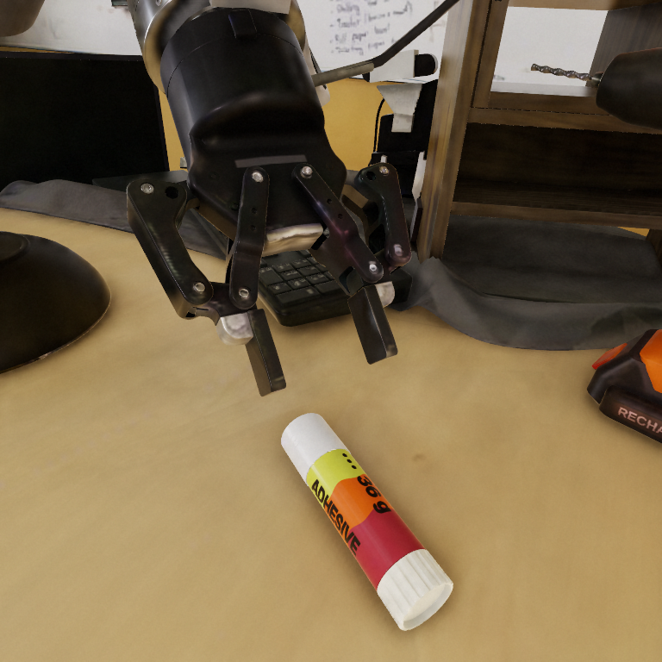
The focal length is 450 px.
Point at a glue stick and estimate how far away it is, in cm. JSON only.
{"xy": [329, 480], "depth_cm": 22.6}
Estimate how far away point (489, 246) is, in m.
0.553
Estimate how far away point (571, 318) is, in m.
0.402
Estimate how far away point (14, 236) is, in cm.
39.0
